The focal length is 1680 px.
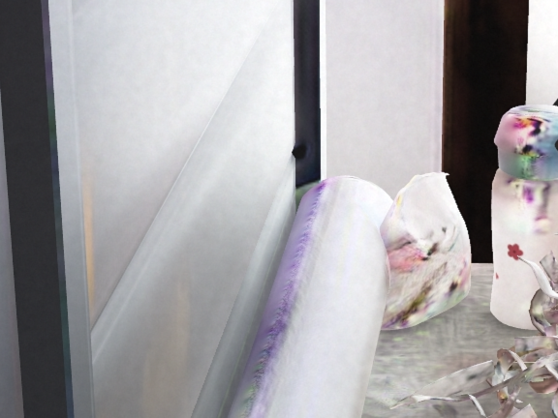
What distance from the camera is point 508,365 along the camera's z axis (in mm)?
1304

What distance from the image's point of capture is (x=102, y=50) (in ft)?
2.417

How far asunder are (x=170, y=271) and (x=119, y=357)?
0.432ft

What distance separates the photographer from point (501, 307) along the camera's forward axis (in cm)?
143.4

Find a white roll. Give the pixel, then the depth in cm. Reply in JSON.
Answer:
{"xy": [333, 274], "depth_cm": 129.9}

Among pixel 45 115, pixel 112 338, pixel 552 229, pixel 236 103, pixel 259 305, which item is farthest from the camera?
pixel 552 229

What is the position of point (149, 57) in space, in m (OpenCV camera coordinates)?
(-0.065, -0.076, 0.841)

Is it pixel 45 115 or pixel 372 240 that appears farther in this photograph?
pixel 372 240

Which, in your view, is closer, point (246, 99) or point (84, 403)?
point (84, 403)

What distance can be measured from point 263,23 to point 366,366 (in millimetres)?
268

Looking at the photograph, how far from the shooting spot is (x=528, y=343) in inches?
49.39

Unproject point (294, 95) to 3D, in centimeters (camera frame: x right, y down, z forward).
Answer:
(1.4, -10.1, 148.9)

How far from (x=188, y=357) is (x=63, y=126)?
15.62 inches

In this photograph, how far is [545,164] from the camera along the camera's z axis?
4.518 ft

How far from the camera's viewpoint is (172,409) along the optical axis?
93.1 centimetres

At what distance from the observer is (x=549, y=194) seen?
1.383 meters

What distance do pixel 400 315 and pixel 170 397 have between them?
0.520 meters

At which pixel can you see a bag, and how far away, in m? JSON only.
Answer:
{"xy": [418, 257], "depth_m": 1.410}

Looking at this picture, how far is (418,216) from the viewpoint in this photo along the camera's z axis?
141.6cm
